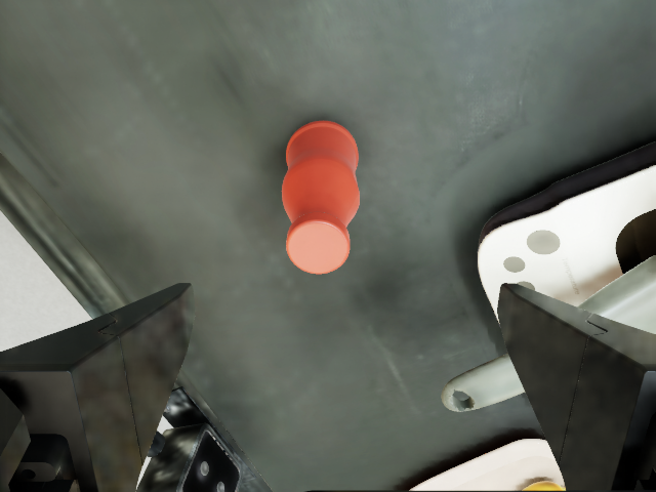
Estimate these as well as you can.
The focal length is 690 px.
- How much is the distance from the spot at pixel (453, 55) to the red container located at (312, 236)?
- 99 mm.
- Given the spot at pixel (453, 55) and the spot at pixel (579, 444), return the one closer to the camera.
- The spot at pixel (579, 444).
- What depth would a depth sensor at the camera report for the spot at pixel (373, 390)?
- 364 mm.
